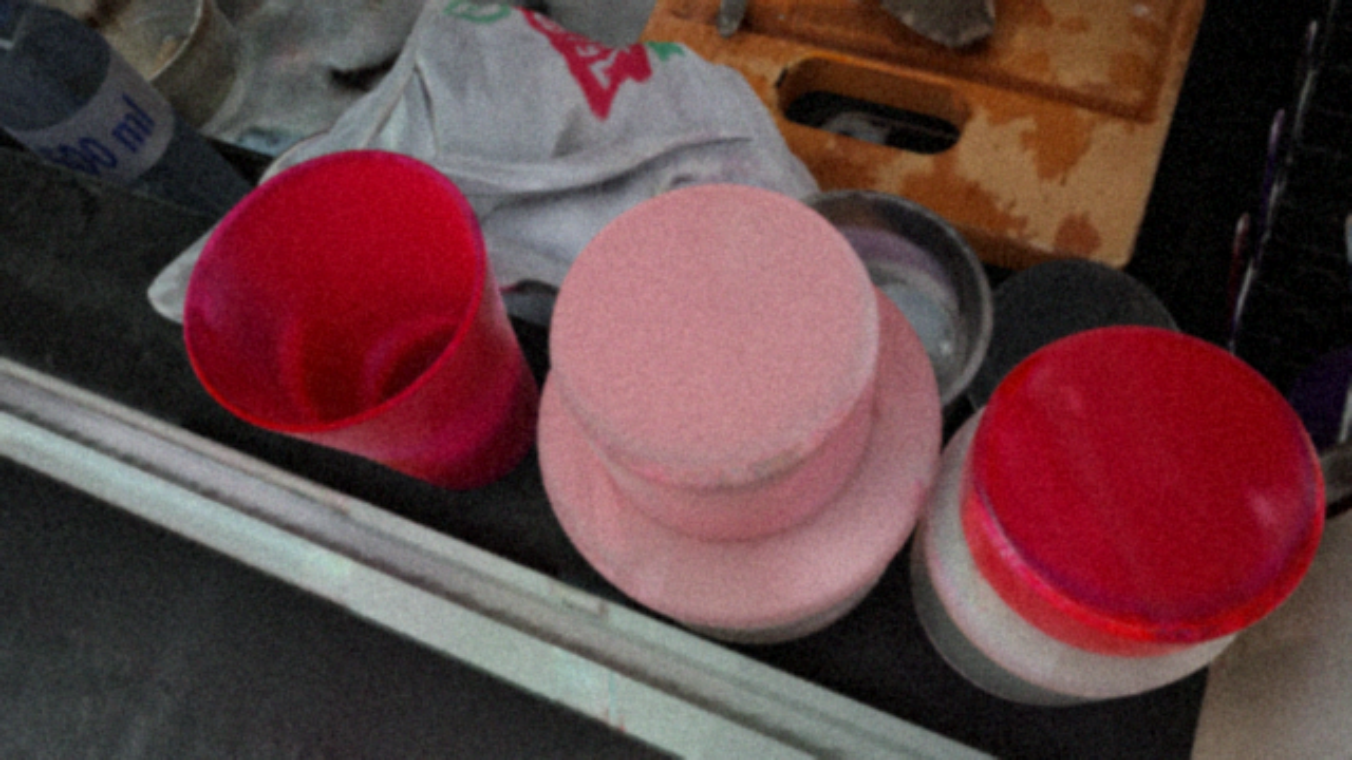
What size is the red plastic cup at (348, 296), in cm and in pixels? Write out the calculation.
Real size ≈ 8.2 cm
Opposite edges: (202, 247), (523, 355)
Apparent size = √((523 - 202)² + (355 - 247)²) = 339 px
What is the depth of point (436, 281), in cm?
27.7
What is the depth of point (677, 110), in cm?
36.1
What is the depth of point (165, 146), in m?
0.470
